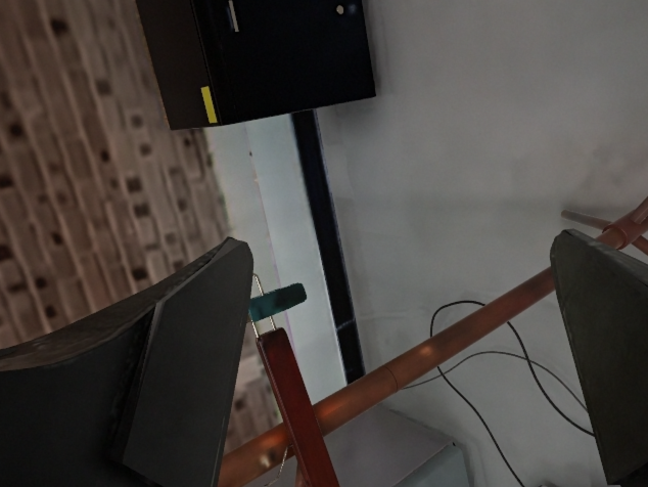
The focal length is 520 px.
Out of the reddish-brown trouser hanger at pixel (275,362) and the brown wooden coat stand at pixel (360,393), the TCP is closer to the reddish-brown trouser hanger.
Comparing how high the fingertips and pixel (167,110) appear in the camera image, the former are lower.
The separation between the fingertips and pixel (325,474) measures 0.404 metres.
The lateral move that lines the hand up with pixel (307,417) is 0.070 metres to the left.
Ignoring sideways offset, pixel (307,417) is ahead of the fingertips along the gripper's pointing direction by 0.051 metres.
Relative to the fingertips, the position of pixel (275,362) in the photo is lower.
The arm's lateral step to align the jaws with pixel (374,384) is 0.008 metres to the left.
